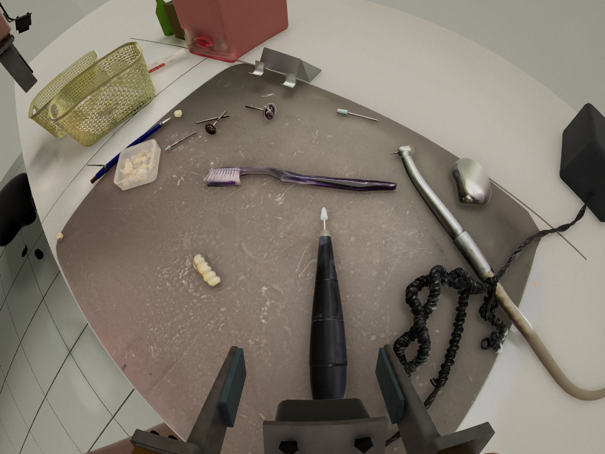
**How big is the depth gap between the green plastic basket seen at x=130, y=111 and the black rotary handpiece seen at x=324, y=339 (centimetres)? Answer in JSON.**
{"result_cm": 14.5}

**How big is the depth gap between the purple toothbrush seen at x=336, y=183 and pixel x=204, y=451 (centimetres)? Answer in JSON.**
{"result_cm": 18.0}

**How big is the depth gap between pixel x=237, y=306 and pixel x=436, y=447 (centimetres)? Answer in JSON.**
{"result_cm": 15.5}

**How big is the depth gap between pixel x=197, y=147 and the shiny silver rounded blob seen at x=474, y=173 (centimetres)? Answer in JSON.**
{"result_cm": 5.8}

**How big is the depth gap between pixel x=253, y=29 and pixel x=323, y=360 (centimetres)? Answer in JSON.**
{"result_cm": 17.3}

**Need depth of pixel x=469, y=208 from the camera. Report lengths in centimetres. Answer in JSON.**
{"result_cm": 24.5}

